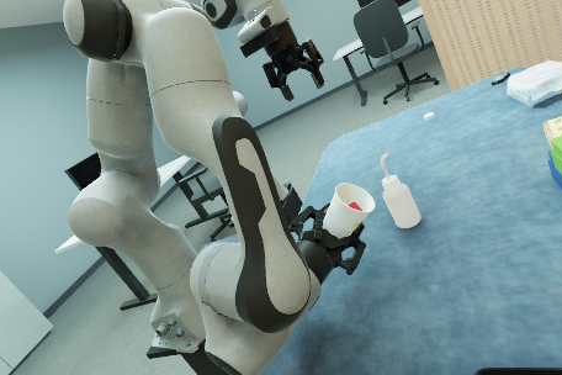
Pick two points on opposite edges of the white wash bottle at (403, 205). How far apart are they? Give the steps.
Physical size: about 5.0 cm
Edge pixels: (390, 212), (413, 201)
Apparent size = sqrt((413 - 390)^2 + (212 - 201)^2) = 25 px
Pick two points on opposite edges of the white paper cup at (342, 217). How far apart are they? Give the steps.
Physical size: about 9.9 cm
Edge pixels: (333, 235), (360, 188)
Apparent size = sqrt((360 - 333)^2 + (235 - 188)^2) = 54 px
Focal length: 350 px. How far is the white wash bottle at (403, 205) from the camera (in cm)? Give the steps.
Depth = focal length * physical size / apparent size = 350 * 5.0 / 25 = 70.0 cm
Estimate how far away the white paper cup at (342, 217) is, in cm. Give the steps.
Depth = focal length * physical size / apparent size = 350 * 9.9 / 54 = 64.2 cm
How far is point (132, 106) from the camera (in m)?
0.593
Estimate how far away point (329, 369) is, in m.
0.528
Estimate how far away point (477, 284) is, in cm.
52.6
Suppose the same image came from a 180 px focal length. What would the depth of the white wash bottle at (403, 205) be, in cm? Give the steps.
Depth = focal length * physical size / apparent size = 180 * 5.0 / 25 = 36.0 cm
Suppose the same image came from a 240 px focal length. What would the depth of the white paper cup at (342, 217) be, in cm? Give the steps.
Depth = focal length * physical size / apparent size = 240 * 9.9 / 54 = 44.0 cm
